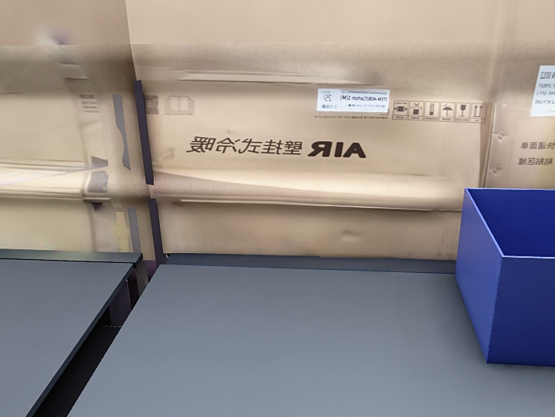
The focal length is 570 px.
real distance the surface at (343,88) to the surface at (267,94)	15.7 cm
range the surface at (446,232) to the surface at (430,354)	35.9 cm
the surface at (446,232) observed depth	125.4 cm
